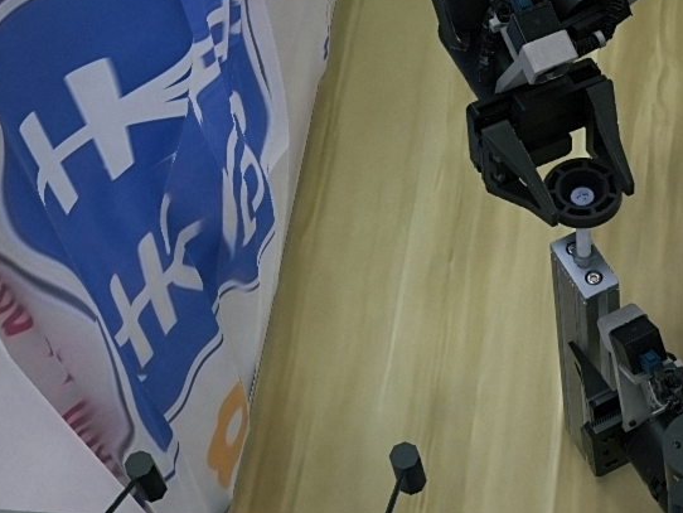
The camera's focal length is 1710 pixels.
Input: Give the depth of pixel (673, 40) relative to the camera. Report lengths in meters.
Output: 1.8 m
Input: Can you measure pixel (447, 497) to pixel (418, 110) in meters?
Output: 0.5 m
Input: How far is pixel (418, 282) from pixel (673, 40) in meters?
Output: 0.4 m
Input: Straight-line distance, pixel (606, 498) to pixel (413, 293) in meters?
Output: 0.3 m
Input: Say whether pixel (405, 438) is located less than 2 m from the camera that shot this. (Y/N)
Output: Y
